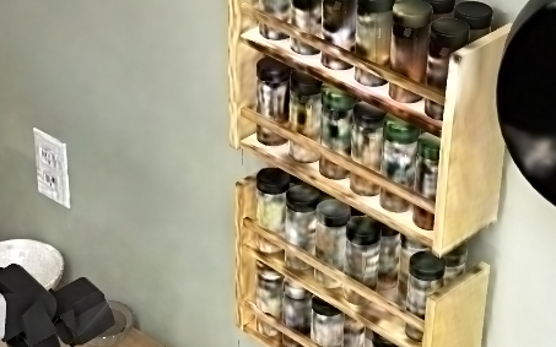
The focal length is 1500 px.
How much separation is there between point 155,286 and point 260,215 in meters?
0.429

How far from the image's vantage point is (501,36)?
4.942 feet

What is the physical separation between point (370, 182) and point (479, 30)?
0.232 m

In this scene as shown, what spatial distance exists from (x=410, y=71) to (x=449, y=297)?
266 mm

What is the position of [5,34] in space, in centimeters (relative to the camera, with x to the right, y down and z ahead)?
(-38.9, -19.9, 220.1)

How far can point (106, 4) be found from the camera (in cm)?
201.2

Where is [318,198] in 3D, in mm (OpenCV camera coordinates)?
(47, 29, 1766)

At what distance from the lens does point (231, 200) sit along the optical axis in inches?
78.53

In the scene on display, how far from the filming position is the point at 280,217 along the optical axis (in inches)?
71.30

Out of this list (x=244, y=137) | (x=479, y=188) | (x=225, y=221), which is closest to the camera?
(x=479, y=188)

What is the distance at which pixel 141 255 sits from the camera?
2189mm

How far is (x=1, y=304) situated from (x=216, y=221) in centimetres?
43.5

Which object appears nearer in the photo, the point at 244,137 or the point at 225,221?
the point at 244,137

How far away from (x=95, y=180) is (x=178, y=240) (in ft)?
0.559

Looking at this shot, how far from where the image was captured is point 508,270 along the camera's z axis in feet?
5.562

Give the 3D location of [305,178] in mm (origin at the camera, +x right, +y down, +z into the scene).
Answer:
(31, 6, 1711)

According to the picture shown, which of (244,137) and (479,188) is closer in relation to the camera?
(479,188)

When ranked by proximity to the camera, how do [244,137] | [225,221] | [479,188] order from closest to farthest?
[479,188] < [244,137] < [225,221]

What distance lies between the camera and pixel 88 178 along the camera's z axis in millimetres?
2202

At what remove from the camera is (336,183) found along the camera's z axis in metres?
1.694

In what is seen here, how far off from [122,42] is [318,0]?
47.3 cm

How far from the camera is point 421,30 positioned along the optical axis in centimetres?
152.4
